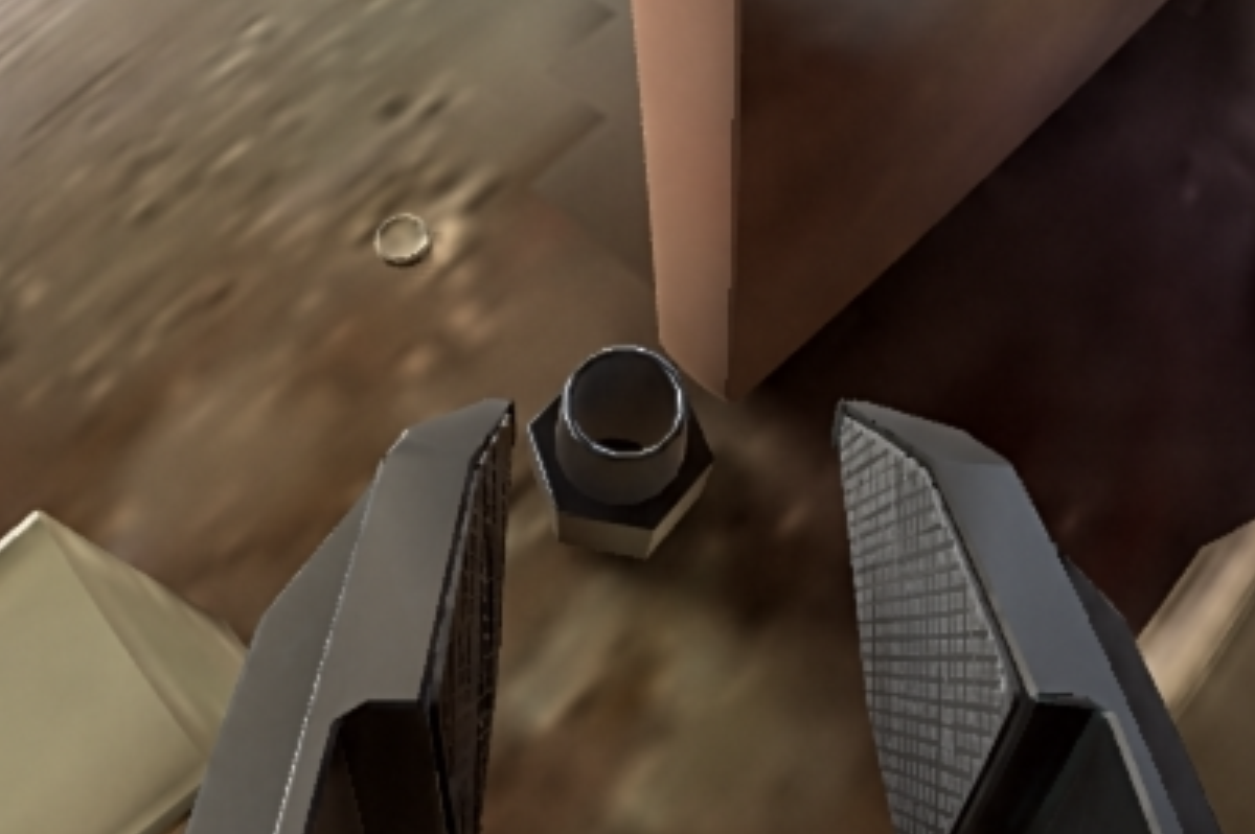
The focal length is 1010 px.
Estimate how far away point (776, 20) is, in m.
0.089
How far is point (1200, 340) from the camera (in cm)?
15.2
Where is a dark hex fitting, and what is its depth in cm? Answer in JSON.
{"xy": [672, 468], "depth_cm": 12.3}
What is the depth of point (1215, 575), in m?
0.119
